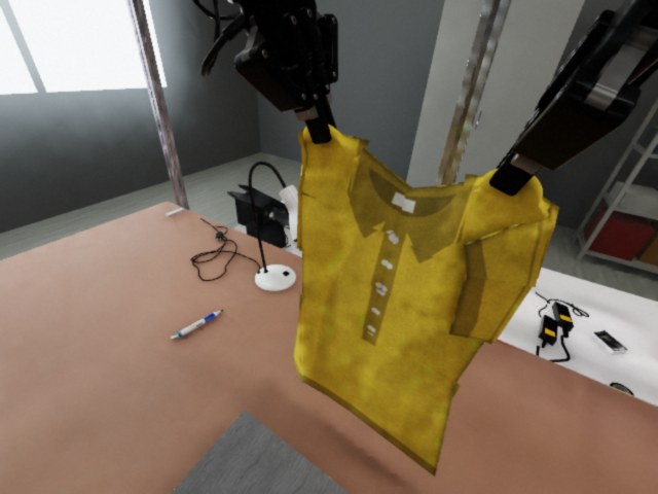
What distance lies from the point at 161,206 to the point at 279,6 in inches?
55.38

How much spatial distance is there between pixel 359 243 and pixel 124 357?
712 millimetres

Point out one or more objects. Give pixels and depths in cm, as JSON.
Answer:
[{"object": "white desk lamp", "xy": [285, 274], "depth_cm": 98.6}, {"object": "adapter", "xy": [547, 333], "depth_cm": 93.1}, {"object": "yellow shirt", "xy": [379, 354], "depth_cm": 42.1}]

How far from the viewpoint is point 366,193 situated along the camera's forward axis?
0.317 m

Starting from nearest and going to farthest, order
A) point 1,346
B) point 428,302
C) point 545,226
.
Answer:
point 545,226
point 428,302
point 1,346

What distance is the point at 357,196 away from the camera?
0.323 m

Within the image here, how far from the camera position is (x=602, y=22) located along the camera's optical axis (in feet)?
0.461

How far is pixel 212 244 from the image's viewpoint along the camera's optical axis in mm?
1154

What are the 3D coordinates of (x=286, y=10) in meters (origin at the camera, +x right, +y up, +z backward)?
(-0.034, 0.186, -0.229)

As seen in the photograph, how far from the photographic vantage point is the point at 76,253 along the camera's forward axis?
1052 millimetres

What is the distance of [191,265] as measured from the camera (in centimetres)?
103.8

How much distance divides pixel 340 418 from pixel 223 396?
26.6 centimetres

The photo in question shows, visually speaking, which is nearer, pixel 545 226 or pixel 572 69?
pixel 572 69

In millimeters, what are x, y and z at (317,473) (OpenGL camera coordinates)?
(-19, -364, -465)

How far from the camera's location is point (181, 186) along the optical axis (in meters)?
1.398

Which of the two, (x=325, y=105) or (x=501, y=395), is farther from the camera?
(x=501, y=395)

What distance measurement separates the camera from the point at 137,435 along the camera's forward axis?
57.6 cm

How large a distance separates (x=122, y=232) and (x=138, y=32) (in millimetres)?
745
